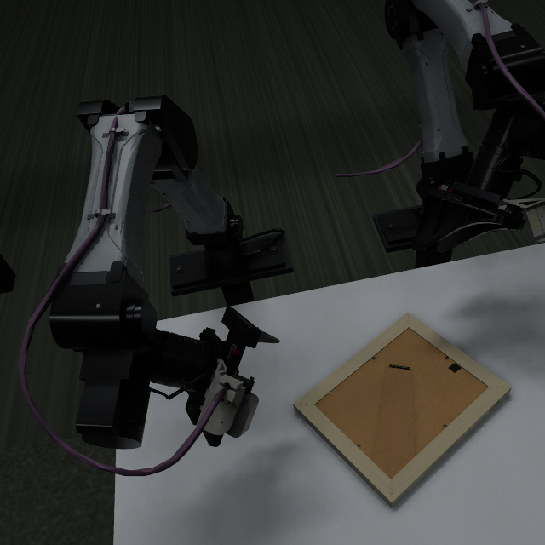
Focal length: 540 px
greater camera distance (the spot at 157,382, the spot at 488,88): spot at 488,88
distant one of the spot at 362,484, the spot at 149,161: spot at 362,484
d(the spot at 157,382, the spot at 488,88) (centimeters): 52.4
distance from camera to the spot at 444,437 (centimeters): 71.6
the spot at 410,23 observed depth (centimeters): 84.5
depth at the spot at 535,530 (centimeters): 63.6
